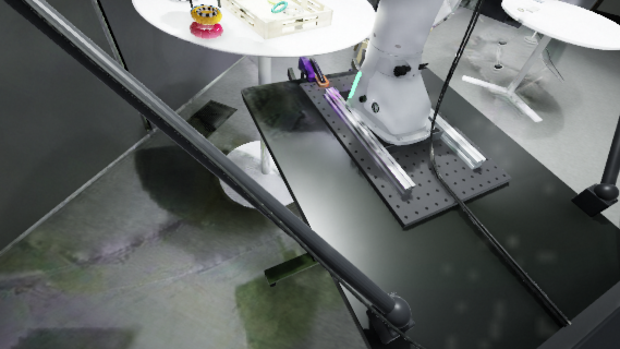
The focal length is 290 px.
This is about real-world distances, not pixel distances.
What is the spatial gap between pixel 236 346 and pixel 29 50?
5.078ft

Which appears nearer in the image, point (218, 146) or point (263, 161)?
point (263, 161)

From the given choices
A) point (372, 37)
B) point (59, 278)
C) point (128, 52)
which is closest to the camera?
point (372, 37)

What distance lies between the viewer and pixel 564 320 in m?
0.432

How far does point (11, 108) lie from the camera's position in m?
1.294

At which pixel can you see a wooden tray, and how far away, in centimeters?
(256, 7), 107.7 centimeters

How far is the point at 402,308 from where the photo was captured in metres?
0.368

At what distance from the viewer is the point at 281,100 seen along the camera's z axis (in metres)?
0.735

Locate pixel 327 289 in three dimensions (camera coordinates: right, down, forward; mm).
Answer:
(91, 597, 1498)

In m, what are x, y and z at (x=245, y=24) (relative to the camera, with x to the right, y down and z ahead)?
(-0.211, -0.492, 0.977)

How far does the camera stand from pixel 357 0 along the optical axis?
4.147ft

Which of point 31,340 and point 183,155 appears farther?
point 183,155

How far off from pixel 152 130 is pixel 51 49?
79.7cm

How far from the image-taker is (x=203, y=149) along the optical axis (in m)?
0.292

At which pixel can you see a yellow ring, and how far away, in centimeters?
(197, 19), 87.9 centimeters

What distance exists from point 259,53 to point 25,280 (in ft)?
5.061

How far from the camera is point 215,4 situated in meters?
1.056

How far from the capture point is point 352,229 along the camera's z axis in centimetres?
51.5

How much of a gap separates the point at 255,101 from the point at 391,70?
0.328 m
